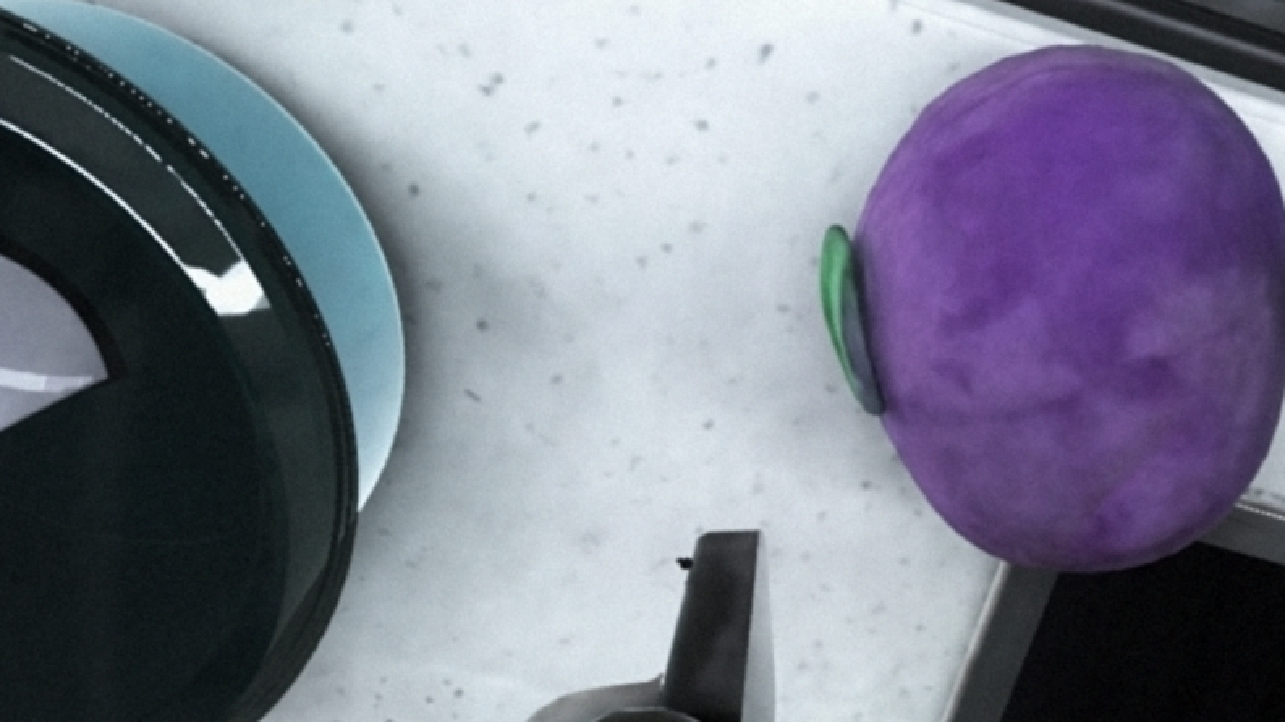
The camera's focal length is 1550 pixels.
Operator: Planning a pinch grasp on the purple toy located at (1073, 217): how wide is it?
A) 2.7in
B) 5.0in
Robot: A)
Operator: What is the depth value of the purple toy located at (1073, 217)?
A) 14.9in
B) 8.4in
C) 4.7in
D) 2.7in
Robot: B)
